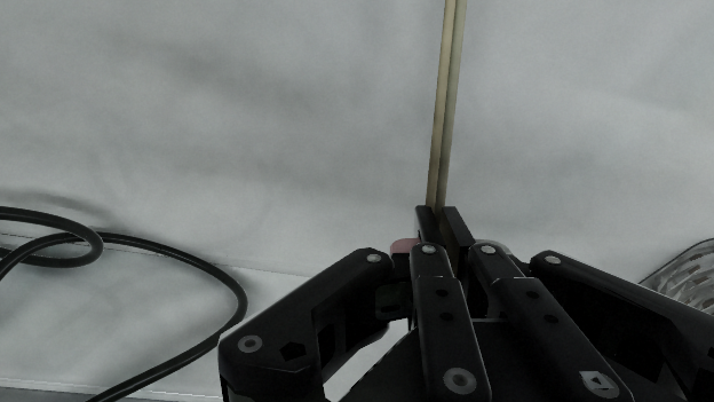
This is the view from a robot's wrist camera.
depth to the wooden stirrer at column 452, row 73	14 centimeters
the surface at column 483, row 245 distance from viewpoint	13 centimeters
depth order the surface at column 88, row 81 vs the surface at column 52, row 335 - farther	The surface at column 52, row 335
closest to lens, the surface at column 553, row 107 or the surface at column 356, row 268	The surface at column 356, row 268
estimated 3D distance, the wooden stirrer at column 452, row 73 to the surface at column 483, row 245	6 centimeters
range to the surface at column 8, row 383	25 centimeters
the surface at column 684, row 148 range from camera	25 centimeters
